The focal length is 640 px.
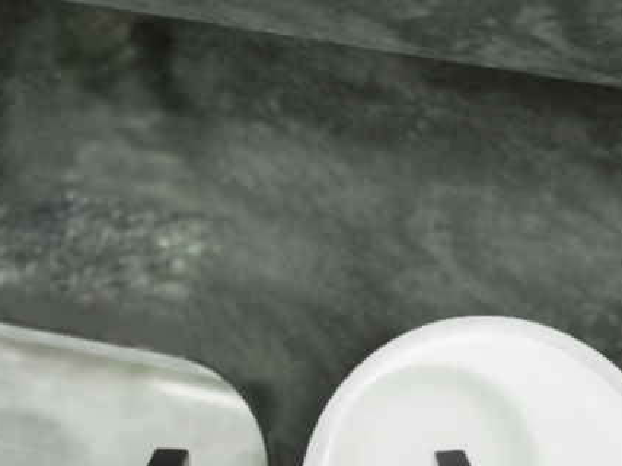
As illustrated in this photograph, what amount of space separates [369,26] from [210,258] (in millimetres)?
101

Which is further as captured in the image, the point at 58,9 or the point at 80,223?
the point at 58,9

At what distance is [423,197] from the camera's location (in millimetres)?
234

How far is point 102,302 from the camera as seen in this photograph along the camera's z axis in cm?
22.8

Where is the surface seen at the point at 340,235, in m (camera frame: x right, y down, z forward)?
(0.011, 0.001, 0.231)

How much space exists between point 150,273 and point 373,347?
8.4 centimetres

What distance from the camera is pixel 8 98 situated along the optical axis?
0.249m

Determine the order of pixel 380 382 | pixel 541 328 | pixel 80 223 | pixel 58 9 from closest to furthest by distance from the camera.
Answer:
1. pixel 541 328
2. pixel 380 382
3. pixel 80 223
4. pixel 58 9

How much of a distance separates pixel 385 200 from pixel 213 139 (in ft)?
0.223

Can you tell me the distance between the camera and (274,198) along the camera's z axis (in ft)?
0.773

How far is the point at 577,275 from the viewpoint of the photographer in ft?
0.739

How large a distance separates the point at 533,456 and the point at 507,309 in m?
0.051

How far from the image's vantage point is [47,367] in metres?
0.361

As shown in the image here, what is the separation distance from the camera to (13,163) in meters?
0.242

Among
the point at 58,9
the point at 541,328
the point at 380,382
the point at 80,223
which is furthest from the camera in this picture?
the point at 58,9

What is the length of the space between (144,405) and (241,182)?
0.180 meters

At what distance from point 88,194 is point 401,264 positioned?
0.118 meters

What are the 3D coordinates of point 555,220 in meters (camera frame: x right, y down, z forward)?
(0.088, -0.004, 0.231)

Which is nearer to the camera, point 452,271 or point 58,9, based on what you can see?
point 452,271

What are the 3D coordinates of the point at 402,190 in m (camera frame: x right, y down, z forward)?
(0.034, -0.015, 0.235)

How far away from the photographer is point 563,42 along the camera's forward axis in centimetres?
22.3

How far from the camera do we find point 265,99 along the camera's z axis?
246 mm
